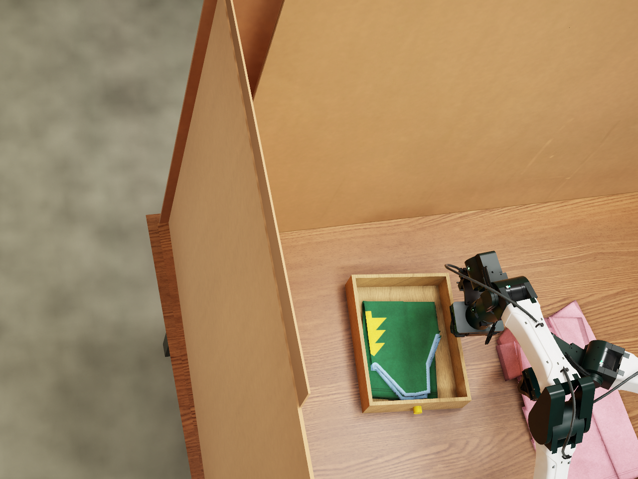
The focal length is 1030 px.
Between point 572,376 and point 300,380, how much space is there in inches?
28.74

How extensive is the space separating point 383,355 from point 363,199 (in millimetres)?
334

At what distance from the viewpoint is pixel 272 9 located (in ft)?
5.28

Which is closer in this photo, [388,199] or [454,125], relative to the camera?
[454,125]

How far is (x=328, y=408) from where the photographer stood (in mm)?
2131

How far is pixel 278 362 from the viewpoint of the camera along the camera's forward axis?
4.445ft

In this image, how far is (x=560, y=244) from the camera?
95.82 inches

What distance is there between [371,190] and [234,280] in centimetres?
66.3

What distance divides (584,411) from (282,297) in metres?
0.76

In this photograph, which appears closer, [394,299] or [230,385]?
[230,385]

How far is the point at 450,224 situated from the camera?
2.39m

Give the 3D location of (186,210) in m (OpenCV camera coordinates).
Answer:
(-0.255, -0.055, 1.989)

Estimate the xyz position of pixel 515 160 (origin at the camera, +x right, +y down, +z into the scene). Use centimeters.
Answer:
(42.0, -16.8, 221.6)

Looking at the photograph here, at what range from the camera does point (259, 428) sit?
4.912 ft

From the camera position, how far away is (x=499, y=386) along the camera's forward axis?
2.24 metres

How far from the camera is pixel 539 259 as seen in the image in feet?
7.88

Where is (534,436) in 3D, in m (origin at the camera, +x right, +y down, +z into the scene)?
(0.388, 0.355, 1.864)

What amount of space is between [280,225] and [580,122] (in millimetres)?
666

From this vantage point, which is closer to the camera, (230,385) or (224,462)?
(230,385)

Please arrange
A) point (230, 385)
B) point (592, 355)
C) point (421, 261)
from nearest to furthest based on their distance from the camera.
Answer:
point (230, 385) → point (592, 355) → point (421, 261)

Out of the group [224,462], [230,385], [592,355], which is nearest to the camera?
[230,385]

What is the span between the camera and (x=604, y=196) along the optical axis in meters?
2.52

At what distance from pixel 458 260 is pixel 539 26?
2.422 feet
